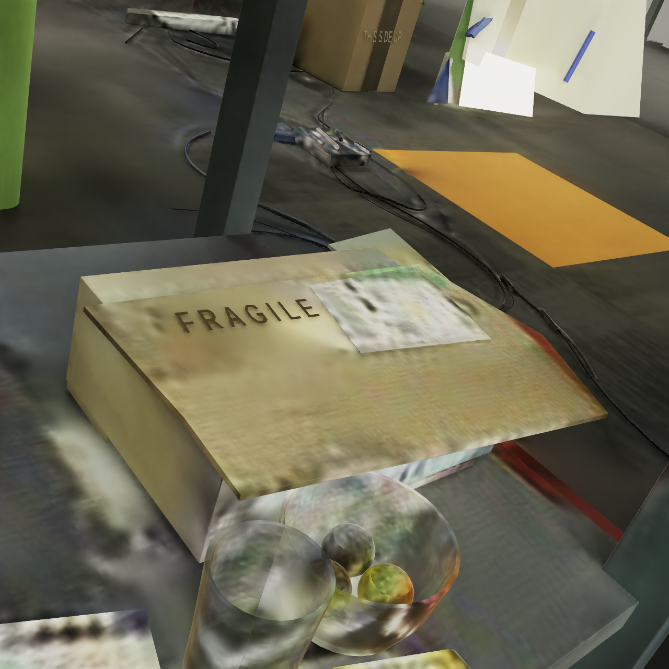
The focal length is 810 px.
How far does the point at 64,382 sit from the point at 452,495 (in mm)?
368

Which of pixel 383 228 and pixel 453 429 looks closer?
pixel 453 429

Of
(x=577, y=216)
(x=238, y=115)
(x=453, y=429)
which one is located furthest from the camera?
(x=577, y=216)

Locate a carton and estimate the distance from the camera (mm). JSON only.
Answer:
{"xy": [359, 337], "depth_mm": 692}

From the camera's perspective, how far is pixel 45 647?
44.4 centimetres

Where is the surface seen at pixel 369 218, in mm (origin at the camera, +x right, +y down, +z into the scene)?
(73, -240, 1679)

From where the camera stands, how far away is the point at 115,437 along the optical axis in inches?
25.85

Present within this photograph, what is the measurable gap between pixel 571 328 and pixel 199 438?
3.607ft

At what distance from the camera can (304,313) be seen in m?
0.706

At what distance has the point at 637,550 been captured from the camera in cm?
68.7

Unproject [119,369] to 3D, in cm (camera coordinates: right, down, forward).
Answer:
(-16.8, 2.8, 63.3)

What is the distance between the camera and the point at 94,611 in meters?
0.536

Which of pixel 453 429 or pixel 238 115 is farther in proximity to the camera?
pixel 238 115

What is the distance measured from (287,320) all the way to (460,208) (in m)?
1.281

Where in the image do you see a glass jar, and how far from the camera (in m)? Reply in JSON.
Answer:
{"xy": [245, 611], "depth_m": 0.550}

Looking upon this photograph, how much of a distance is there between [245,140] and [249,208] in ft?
0.325

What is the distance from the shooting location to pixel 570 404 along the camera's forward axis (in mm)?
702

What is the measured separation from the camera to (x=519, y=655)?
605 millimetres

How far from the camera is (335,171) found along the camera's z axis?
187.4cm
